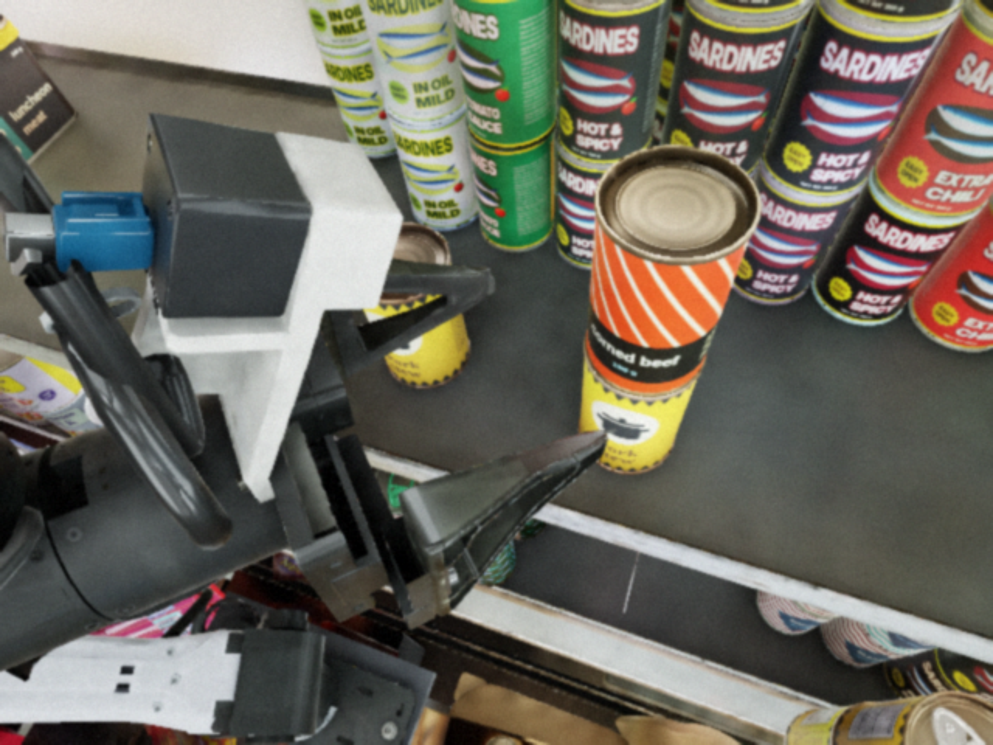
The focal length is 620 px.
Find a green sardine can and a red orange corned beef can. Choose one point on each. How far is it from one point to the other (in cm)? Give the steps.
Green sardine can: pixel (526, 218), depth ~ 40.3 cm
Red orange corned beef can: pixel (664, 292), depth ~ 20.5 cm
Gap across the image ~ 8.2 cm
Depth gap = 40.3 - 20.5 = 19.8 cm
Straight-line distance = sqrt(gap across the image**2 + depth gap**2) = sqrt(8.2**2 + 19.8**2) = 21.4 cm
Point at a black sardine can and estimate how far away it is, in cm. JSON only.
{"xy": [863, 286], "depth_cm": 35.2}
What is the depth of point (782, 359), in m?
0.37
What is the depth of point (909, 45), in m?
0.24
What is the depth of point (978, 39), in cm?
24.1
